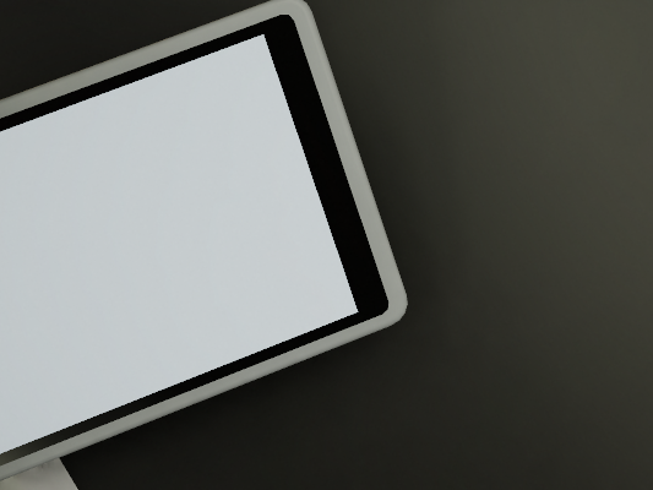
### How far is the point at 610,401 to the point at 189,194?
1) 9.9 inches
2) 17.1 inches
3) 29.4 inches
1

### What's the distance to the point at 189,194 from the camera position?
1) 54.0 inches
2) 33.6 inches
2

### What's the straight distance from the point at 185,202 over to the point at 72,368?
1) 3.8 inches
2) 6.5 inches
1

